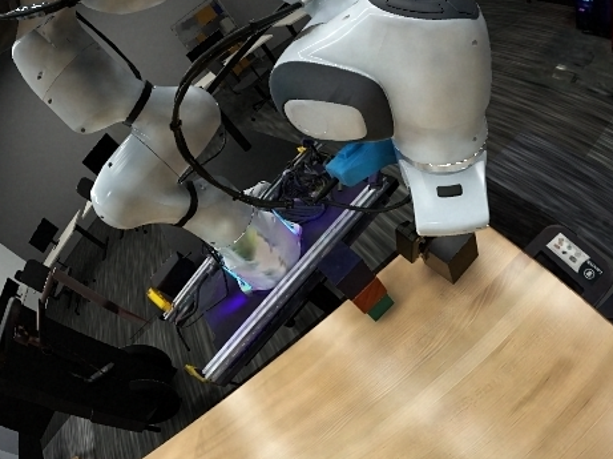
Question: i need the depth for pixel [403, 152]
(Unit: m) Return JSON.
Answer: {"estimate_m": 0.250}

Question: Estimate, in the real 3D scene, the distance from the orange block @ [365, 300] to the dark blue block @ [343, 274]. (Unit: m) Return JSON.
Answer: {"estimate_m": 0.071}

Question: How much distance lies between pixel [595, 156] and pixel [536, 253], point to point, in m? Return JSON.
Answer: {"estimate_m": 1.237}

